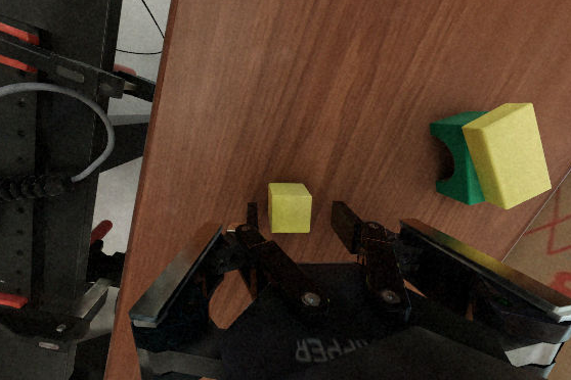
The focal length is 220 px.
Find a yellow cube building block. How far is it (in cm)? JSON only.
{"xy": [292, 215], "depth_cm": 15.4}
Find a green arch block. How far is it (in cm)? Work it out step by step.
Pixel: (453, 188)
Edges: (456, 200), (459, 113)
Size in pixels = sqrt((459 - 456)^2 + (200 - 113)^2) = 87 px
Physical size ≈ 6.4 cm
Depth = focal length * physical size / size in pixels = 220 * 6.4 / 87 = 16.2 cm
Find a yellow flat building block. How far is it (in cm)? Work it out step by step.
Pixel: (516, 179)
Edges: (494, 109), (524, 201)
Size in pixels = sqrt((524 - 494)^2 + (201 - 109)^2) = 97 px
Physical size ≈ 6.2 cm
Depth = focal length * physical size / size in pixels = 220 * 6.2 / 97 = 14.1 cm
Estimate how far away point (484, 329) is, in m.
0.067
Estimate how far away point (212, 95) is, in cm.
15.9
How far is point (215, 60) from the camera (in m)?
0.153
